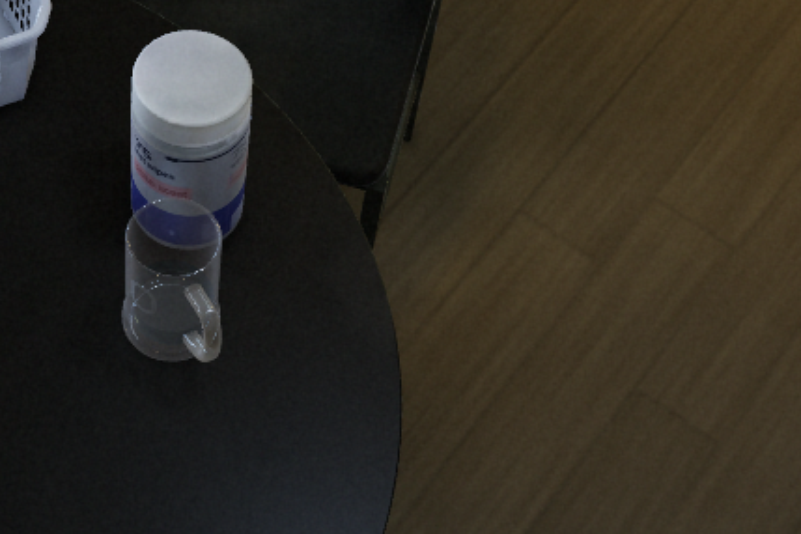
the clear mug measured width = 0.08 metres
